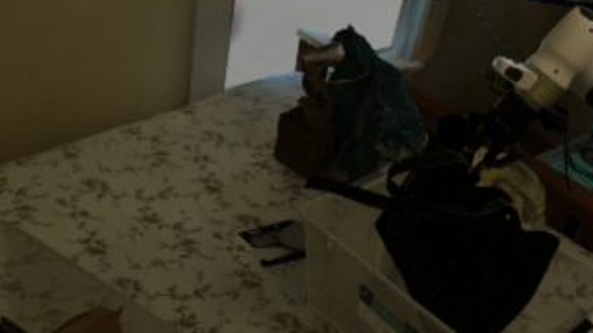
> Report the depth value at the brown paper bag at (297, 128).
2.08 m
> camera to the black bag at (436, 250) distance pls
1.51 m
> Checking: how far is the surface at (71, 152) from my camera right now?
2.11 m
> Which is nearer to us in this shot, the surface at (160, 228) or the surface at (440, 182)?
The surface at (440, 182)
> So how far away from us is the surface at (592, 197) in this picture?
2.03 m
